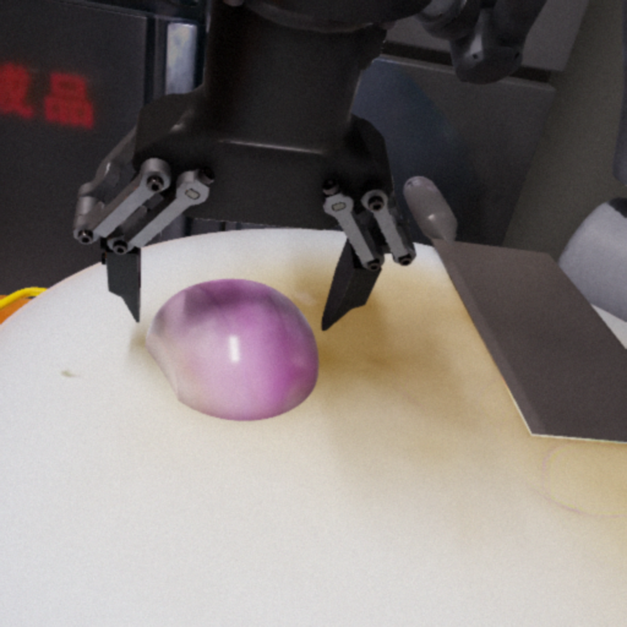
Quick one: depth of the steel cleaver at <544, 377>? ~35.7cm
Quick one: depth of the surface at <452, 277>? ~44.2cm
Quick one: depth of the peeled red onion at <207, 348>? ~28.8cm
Quick one: depth of the surface at <472, 451>? ~30.0cm
